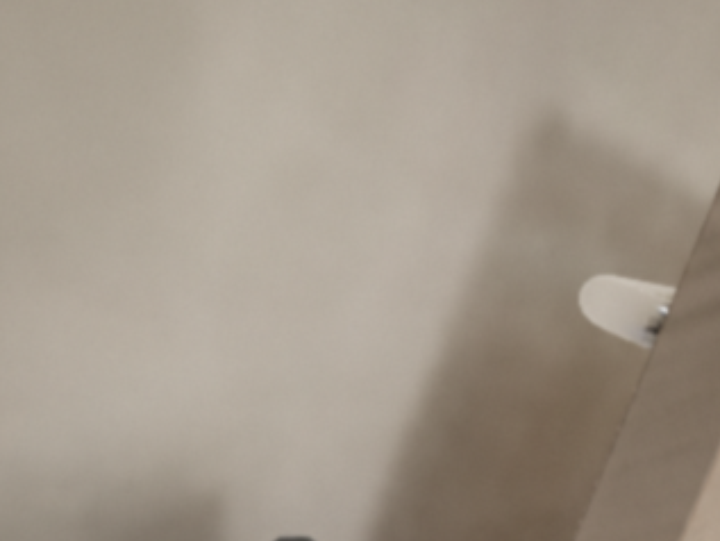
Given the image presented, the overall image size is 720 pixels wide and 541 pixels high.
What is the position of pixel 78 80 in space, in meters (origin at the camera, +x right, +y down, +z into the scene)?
(-0.023, -0.015, 0.083)

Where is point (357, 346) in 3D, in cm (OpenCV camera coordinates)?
(0.0, 1.0, 13.7)

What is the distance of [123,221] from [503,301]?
0.091m

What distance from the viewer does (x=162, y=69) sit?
0.296 feet

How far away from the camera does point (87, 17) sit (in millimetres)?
82

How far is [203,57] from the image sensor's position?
9.4cm

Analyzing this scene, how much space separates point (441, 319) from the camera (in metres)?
0.155

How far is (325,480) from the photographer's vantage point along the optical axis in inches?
5.68

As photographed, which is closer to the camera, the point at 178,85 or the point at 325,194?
the point at 178,85

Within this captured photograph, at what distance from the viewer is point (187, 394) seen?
111 mm

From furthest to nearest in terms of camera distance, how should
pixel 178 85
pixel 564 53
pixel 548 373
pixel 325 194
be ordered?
pixel 548 373 > pixel 564 53 > pixel 325 194 > pixel 178 85

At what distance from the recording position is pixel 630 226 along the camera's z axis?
0.210m

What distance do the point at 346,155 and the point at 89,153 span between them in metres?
0.038

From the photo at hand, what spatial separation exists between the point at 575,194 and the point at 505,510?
7.1 centimetres

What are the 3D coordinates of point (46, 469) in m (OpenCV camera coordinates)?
(-0.030, 0.019, 0.097)

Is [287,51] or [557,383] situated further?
[557,383]

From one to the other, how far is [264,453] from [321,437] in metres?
0.012

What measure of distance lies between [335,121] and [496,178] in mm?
44

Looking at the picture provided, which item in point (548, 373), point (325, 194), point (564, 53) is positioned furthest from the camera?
point (548, 373)

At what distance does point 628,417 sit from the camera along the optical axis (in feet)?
0.420

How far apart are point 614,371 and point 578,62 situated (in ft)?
0.330

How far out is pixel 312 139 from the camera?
0.112 m
